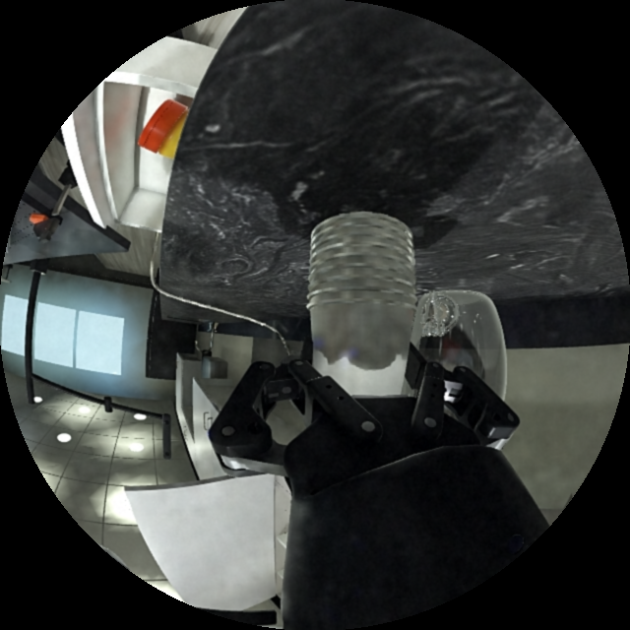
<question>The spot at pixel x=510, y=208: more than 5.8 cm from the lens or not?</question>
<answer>Yes.</answer>
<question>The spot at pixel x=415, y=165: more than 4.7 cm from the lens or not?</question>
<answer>Yes.</answer>
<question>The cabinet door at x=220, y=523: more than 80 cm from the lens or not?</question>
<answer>No.</answer>
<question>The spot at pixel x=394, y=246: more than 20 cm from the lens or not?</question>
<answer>No.</answer>
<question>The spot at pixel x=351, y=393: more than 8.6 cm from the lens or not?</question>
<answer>Yes.</answer>
